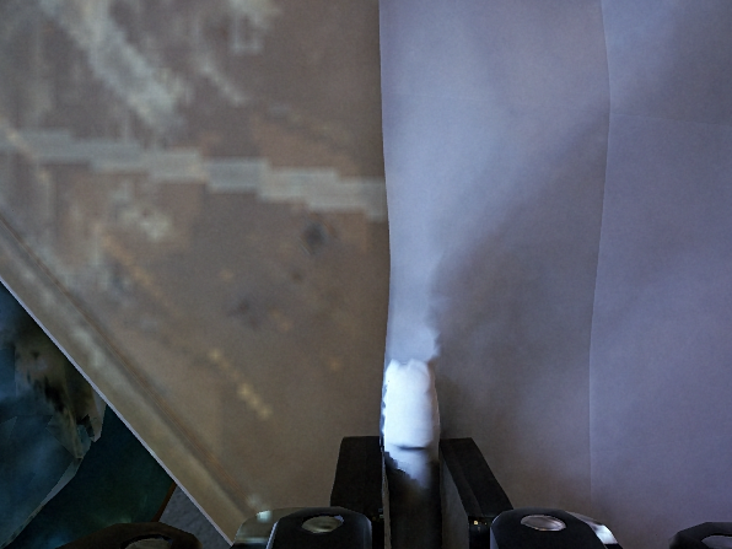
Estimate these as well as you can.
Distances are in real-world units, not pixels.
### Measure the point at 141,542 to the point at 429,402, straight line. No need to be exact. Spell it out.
two inches

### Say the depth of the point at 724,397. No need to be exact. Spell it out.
six inches

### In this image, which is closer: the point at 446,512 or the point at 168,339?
the point at 446,512

